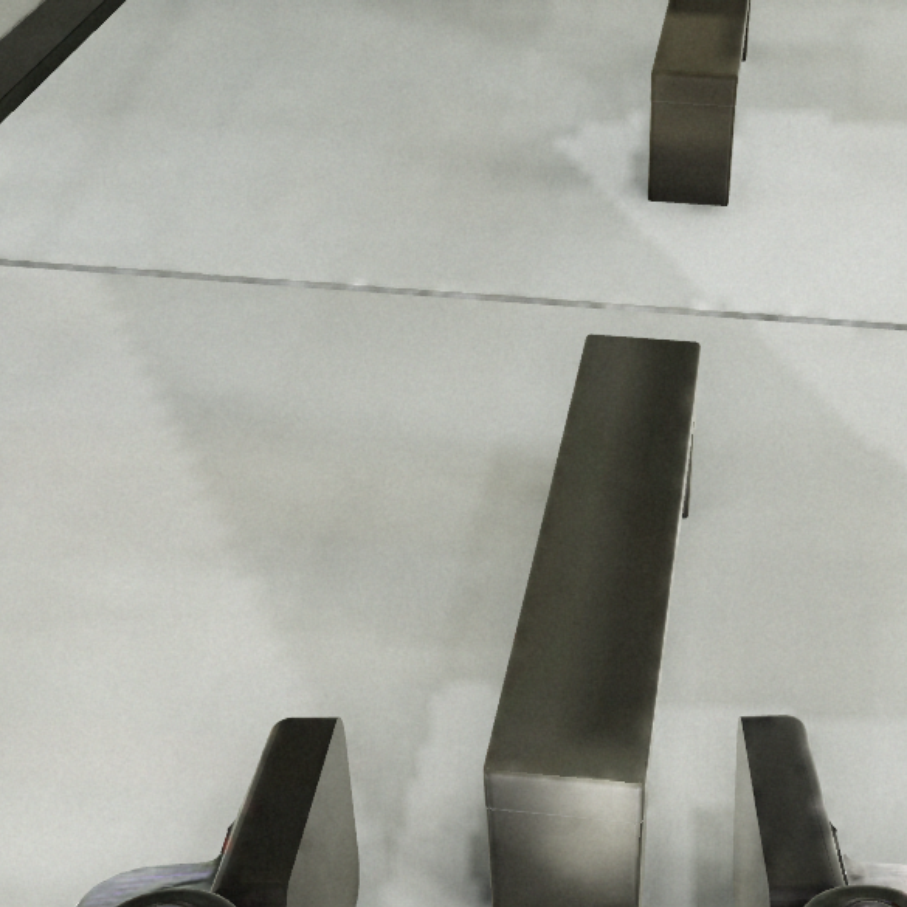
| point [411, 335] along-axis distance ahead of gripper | 11cm |
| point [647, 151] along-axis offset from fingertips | 18cm |
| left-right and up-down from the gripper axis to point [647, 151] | 2cm right and 5cm up |
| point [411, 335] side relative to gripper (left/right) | Left |
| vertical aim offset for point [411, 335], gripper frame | 3cm up |
